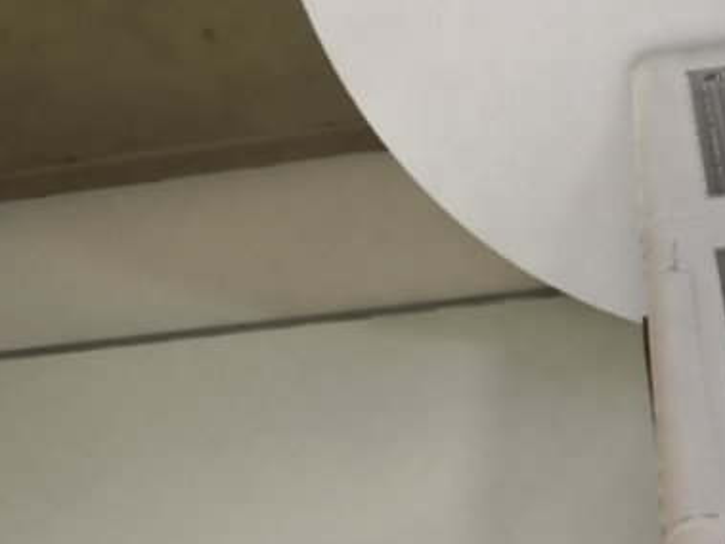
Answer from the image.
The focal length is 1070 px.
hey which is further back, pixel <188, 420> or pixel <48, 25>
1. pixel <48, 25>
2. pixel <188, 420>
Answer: 1. pixel <48, 25>
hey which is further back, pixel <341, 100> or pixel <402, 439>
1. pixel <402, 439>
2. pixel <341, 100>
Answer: 2. pixel <341, 100>
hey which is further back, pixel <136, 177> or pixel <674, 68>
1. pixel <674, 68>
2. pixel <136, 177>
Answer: 2. pixel <136, 177>
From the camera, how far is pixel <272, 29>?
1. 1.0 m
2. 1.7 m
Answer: 2. 1.7 m
